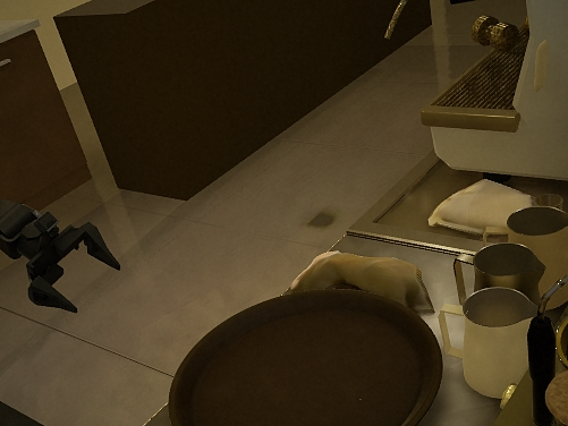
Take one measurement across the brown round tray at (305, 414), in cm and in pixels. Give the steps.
True size ≈ 34.2 cm
Opposite edges: (170, 419), (440, 351)
Apparent size = sqrt((440 - 170)^2 + (419 - 351)^2) = 278 px
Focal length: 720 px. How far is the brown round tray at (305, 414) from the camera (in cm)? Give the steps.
Depth = focal length * true size / apparent size = 720 * 34.2 / 278 = 88.6 cm
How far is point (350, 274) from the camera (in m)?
1.047
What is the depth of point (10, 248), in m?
1.157
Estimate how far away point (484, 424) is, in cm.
80.1
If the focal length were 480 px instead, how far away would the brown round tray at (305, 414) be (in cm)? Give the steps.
Depth = focal length * true size / apparent size = 480 * 34.2 / 278 = 59.1 cm
